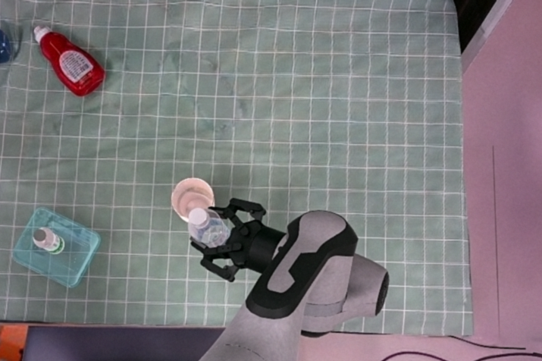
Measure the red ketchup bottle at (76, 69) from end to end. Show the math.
Real size: about 14.8 cm
Edge pixels: (43, 36), (96, 88)
Size in pixels = sqrt((96 - 43)^2 + (88 - 36)^2) = 74 px
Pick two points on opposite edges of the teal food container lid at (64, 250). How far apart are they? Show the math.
Real size: about 14.5 cm
Edge pixels: (24, 230), (90, 263)
Size in pixels = sqrt((90 - 24)^2 + (263 - 230)^2) = 74 px
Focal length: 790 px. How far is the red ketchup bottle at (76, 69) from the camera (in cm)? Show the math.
Depth = focal length * real size / size in pixels = 790 * 14.8 / 74 = 158.0 cm
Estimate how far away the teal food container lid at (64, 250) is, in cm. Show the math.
Depth = focal length * real size / size in pixels = 790 * 14.5 / 74 = 154.8 cm
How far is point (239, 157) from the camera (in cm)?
161.4
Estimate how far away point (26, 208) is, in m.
1.588
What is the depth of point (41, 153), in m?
1.609
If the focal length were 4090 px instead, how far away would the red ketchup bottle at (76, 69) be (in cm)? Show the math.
Depth = focal length * real size / size in pixels = 4090 * 14.8 / 74 = 818.0 cm
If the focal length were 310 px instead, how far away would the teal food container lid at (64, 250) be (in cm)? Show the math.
Depth = focal length * real size / size in pixels = 310 * 14.5 / 74 = 60.7 cm
